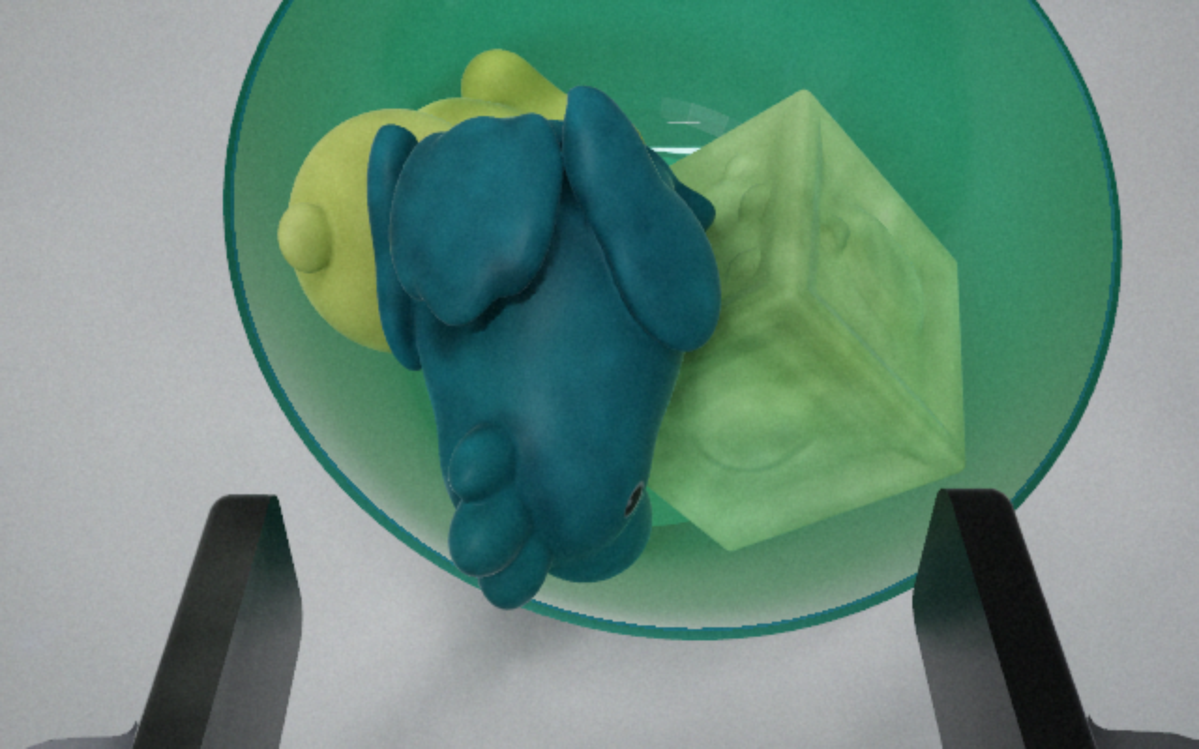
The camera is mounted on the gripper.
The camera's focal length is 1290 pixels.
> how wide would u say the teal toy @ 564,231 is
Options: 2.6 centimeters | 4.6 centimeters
4.6 centimeters
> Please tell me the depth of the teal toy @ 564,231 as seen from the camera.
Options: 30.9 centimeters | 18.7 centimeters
18.7 centimeters
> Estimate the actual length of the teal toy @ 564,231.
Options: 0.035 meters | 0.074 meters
0.074 meters
